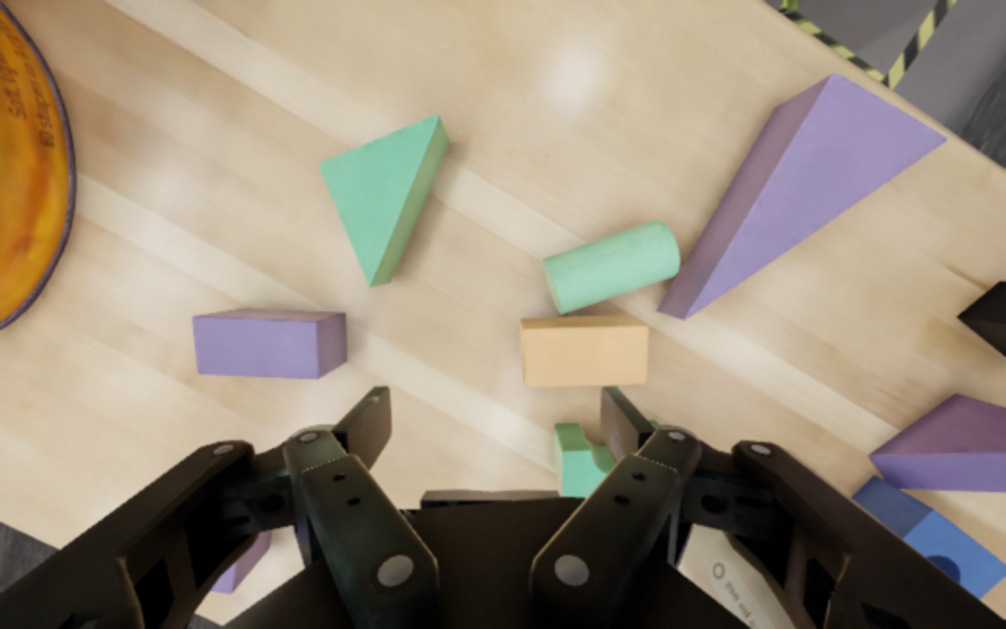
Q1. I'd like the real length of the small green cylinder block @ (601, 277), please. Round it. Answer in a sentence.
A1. At full length, the small green cylinder block @ (601, 277) measures close to 8 cm.

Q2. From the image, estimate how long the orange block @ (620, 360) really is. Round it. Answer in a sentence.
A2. Lengthwise, the orange block @ (620, 360) comes in at around 8 cm.

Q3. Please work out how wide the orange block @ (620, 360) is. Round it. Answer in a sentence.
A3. To grasp the orange block @ (620, 360), the gripper must open about 5 cm.

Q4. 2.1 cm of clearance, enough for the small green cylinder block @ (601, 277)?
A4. No.

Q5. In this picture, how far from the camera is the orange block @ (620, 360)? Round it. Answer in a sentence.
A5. The orange block @ (620, 360) lies at roughly 21 cm from the camera.

